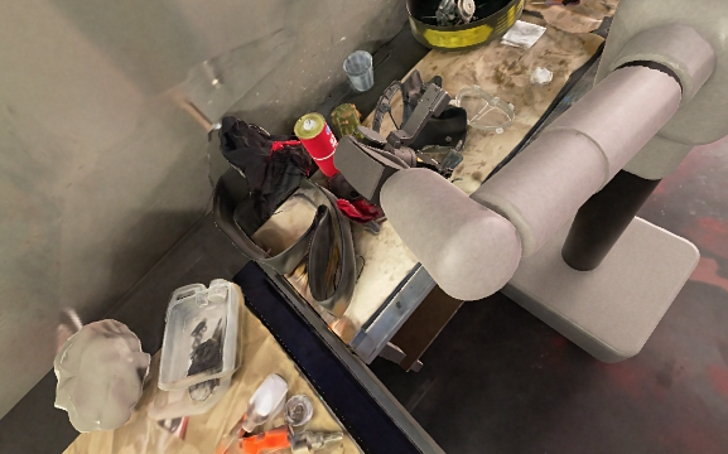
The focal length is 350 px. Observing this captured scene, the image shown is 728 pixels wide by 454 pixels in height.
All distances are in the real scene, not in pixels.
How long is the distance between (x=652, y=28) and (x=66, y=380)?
1318mm

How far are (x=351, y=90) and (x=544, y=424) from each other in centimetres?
138.2

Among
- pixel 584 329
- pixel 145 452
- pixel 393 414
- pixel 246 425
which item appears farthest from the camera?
pixel 584 329

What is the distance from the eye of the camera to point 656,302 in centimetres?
111.4

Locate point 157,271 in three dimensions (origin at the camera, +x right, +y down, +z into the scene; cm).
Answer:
(-63.6, 13.6, 111.9)

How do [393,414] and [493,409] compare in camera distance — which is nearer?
[393,414]

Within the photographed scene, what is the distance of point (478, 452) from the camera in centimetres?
131.7

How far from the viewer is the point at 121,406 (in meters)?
0.849

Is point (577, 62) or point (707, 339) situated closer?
point (577, 62)

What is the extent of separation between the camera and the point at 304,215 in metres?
1.042

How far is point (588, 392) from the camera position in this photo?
50.46 inches

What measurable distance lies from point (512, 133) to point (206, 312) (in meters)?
0.963

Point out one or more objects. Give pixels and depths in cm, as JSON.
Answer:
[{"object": "open plastic container", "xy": [222, 317], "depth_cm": 96.3}, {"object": "white bottle", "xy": [259, 402], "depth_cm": 77.0}, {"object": "black cloth", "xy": [280, 160], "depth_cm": 98.3}, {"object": "black looped band", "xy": [322, 257], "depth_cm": 89.1}, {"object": "grey rag", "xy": [99, 351], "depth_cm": 89.2}]

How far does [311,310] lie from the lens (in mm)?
876

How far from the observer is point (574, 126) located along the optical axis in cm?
35.5

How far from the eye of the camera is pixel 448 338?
1520 millimetres

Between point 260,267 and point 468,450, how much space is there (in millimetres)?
1042

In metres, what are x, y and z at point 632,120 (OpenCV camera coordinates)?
(0.283, -0.112, 0.360)
